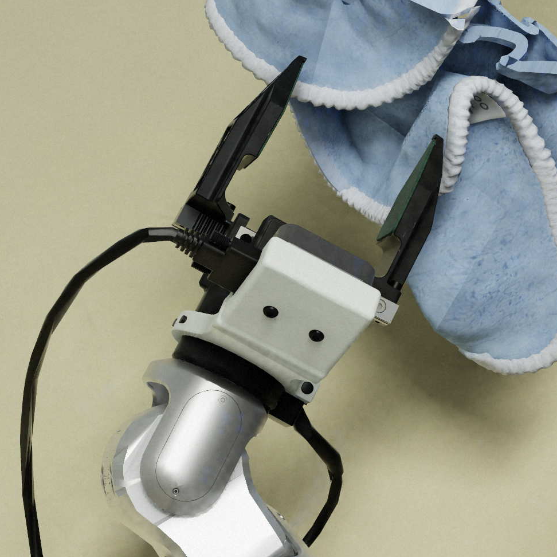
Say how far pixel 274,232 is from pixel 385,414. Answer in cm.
Roughly 25.1cm.
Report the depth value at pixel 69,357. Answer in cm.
Roughly 113.4cm.
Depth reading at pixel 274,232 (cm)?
Roughly 86.9cm.
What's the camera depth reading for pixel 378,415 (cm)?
Roughly 109.6cm.
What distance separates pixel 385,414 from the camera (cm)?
Roughly 109.6cm.
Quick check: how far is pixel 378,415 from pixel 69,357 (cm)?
Roughly 17.1cm.
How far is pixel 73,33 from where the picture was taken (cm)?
Roughly 130.9cm.
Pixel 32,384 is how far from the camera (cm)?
Roughly 88.0cm.
